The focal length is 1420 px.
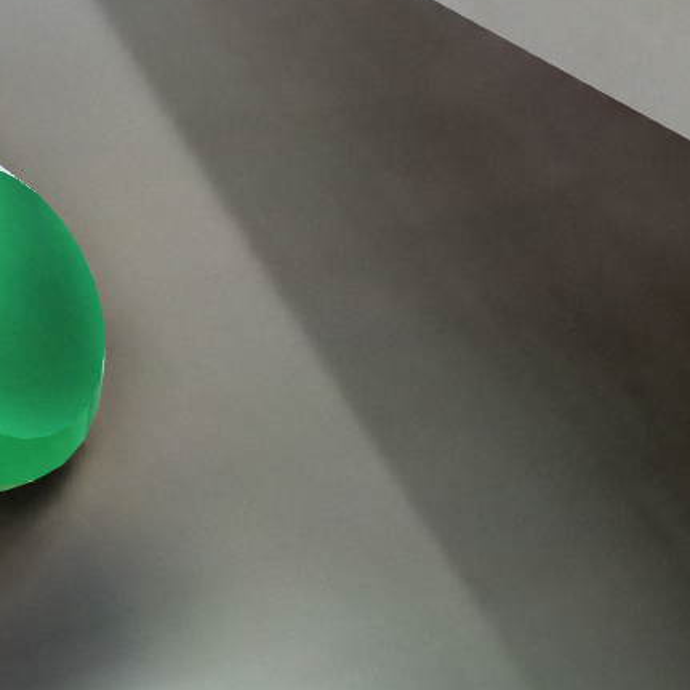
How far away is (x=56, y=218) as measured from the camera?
0.21 meters

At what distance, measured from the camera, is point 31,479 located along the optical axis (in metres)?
0.20

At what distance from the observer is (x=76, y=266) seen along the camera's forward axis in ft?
0.71

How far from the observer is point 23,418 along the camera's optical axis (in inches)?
7.71

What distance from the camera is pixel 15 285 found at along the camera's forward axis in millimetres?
202

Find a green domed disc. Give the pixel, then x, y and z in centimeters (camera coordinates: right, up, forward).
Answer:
[18,345], at (-4.6, 0.0, 19.9)
